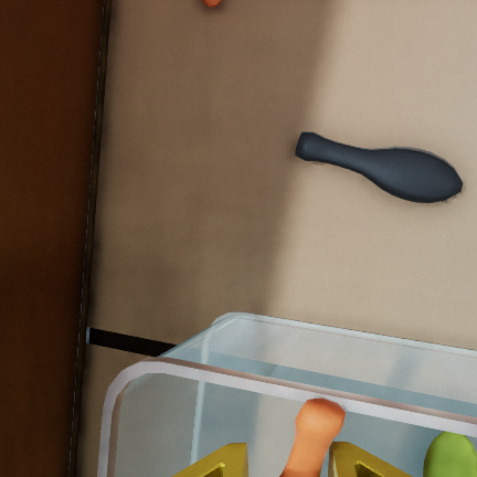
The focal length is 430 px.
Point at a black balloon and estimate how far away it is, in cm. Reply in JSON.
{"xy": [379, 165], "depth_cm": 12.2}
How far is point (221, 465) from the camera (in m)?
0.083
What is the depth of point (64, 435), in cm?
14.8
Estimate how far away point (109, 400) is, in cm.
8.9
